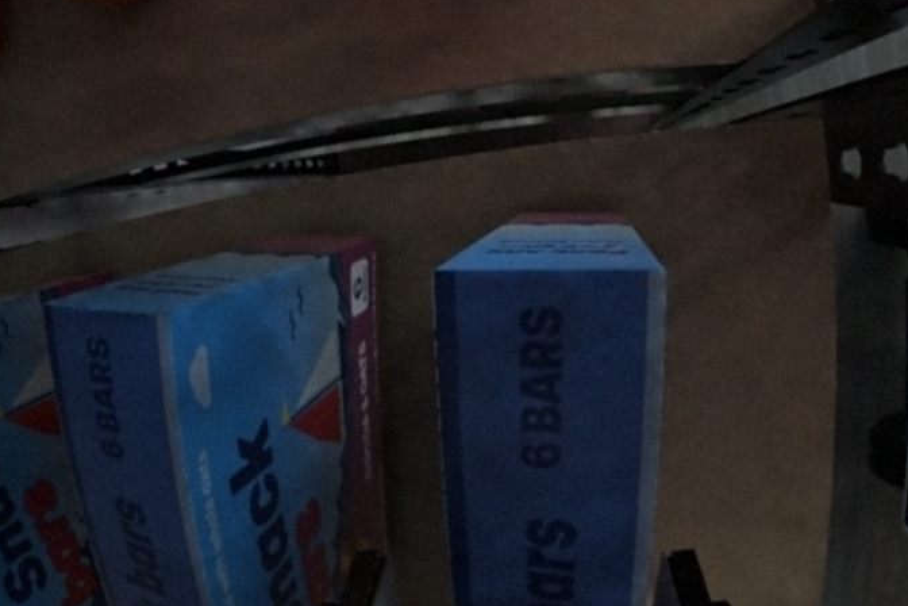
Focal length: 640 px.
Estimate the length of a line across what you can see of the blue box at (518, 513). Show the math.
Real size ≈ 3.7 cm
Opposite edges: (445, 513), (653, 513)
Apparent size = 653 − 445 = 208 px
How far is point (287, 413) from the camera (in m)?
0.165
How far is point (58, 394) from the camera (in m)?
0.116
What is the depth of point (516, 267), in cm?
10.3
